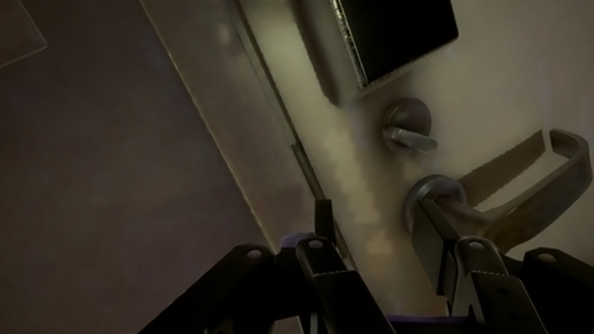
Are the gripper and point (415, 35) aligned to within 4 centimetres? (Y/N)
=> N.
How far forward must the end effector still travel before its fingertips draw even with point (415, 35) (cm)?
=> 8 centimetres.
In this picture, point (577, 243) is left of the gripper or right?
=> Right.
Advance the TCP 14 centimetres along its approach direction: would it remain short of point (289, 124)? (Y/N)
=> N.
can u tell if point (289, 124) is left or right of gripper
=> Left.
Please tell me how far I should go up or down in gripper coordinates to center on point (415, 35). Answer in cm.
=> 7 centimetres up.
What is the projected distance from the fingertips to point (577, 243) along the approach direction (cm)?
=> 17 centimetres.
